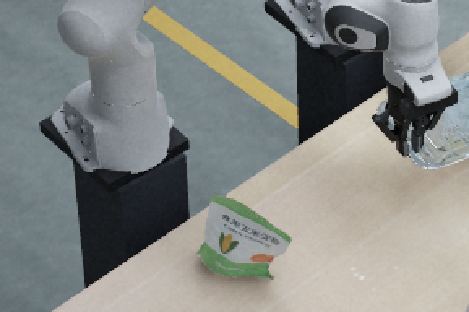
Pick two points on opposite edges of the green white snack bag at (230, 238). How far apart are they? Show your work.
True size ≈ 12.1 cm
Edges: (206, 226), (272, 259)
Apparent size = √((272 - 206)² + (259 - 226)²) = 74 px
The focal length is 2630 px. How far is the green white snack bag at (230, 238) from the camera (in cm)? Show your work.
Depth = focal length · true size / apparent size = 2630 · 12.1 / 74 = 430.0 cm
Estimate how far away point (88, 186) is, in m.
4.539
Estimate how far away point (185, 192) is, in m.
4.570
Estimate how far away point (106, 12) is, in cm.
420.0
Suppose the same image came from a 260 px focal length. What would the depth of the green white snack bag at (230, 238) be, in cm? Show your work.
Depth = focal length · true size / apparent size = 260 · 12.1 / 74 = 42.5 cm
